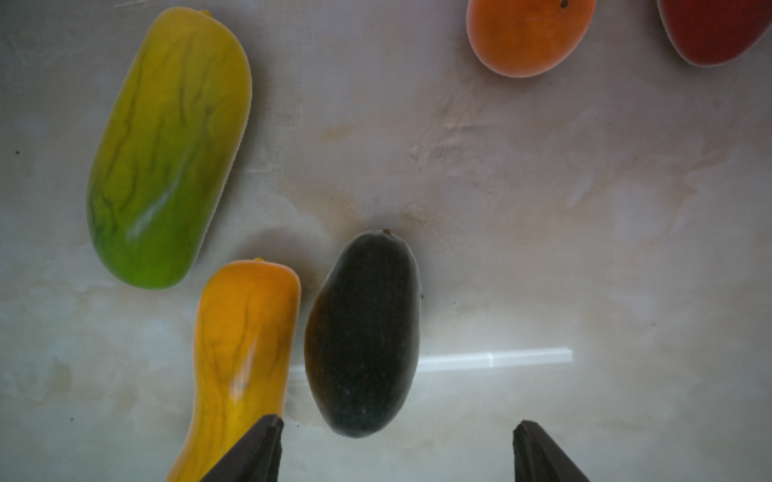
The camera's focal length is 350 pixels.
The width across the dark avocado works out to five centimetres.
Comparing the dark avocado and the green yellow elongated fruit near (161, 236), the one that measures more along its longest axis is the green yellow elongated fruit.
